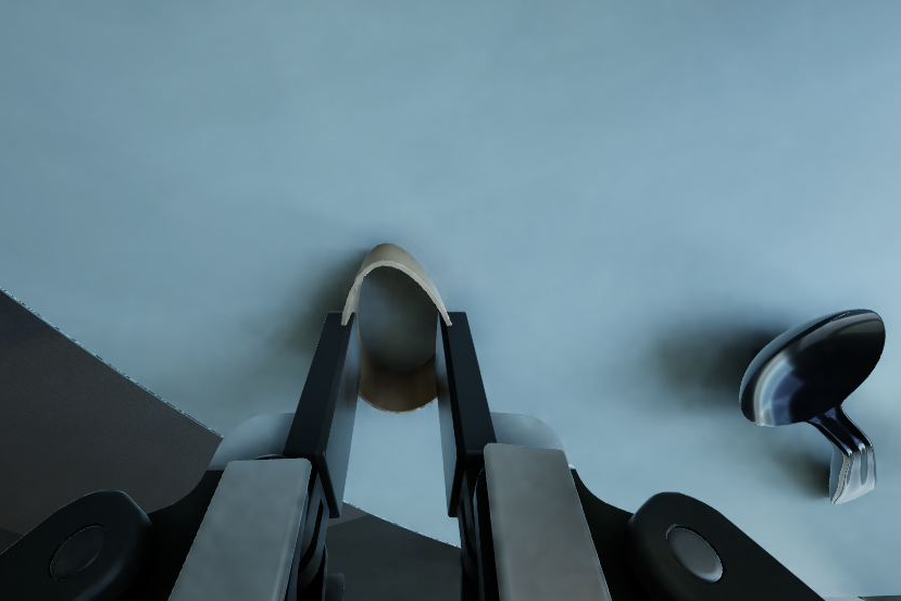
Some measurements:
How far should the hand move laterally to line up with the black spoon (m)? right by 0.127 metres
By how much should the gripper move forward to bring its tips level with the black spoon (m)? roughly 0.005 metres
